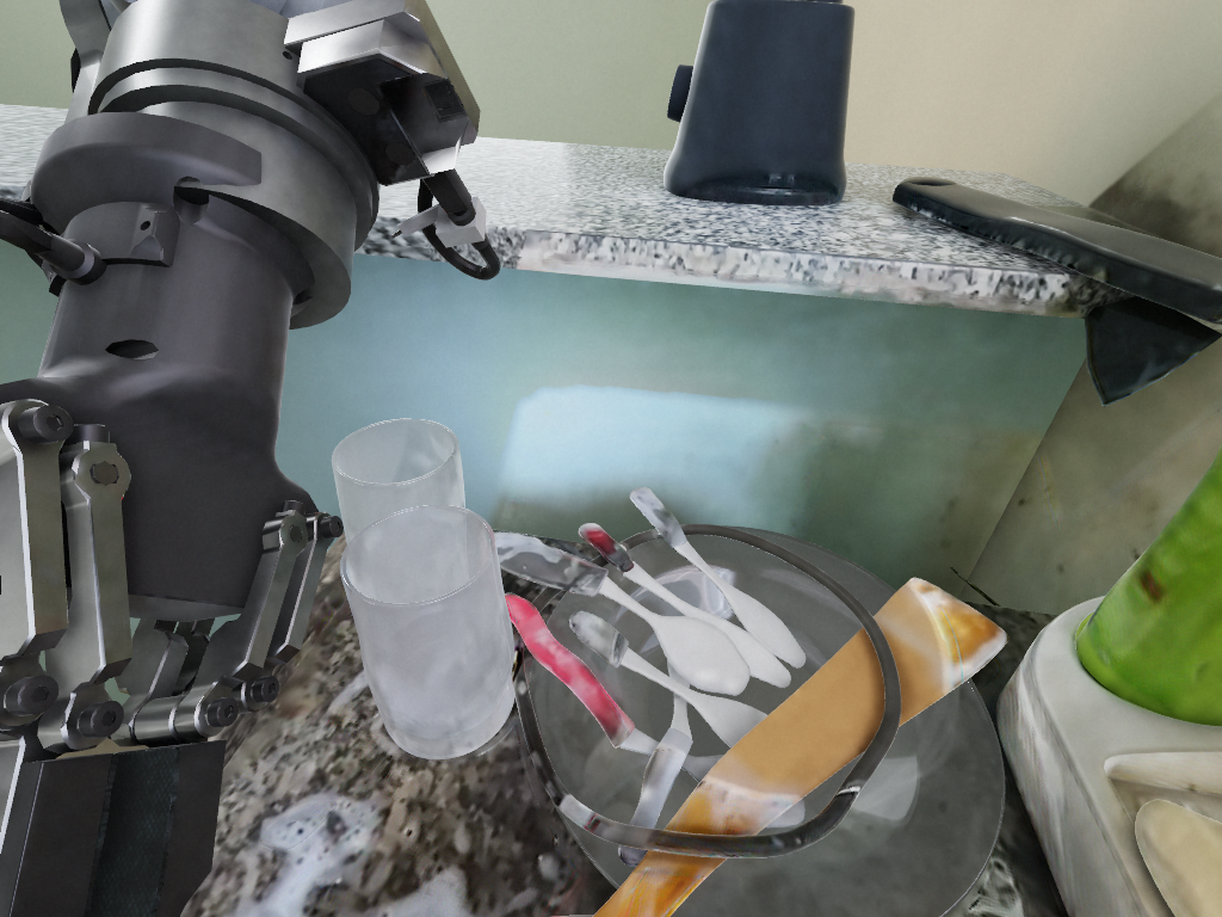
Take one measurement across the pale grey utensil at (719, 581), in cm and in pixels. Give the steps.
True span ~ 14.9 cm
Opposite edges: (631, 492), (803, 665)
Span in the image = sqrt((803 - 631)**2 + (665 - 492)**2) = 244 px
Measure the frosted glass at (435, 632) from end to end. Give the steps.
True span ~ 12.5 cm
Opposite edges: (405, 508), (466, 753)
Span in the image = sqrt((466 - 405)**2 + (753 - 508)**2) = 252 px
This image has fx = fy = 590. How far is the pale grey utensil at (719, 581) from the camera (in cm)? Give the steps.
Depth = focal length * true span / span in the image = 590 * 14.9 / 244 = 36.0 cm
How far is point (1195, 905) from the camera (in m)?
0.21
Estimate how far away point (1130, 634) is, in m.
0.27
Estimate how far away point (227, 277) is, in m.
0.15
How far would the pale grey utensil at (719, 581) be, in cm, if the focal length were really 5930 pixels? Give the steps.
Depth = focal length * true span / span in the image = 5930 * 14.9 / 244 = 362.1 cm
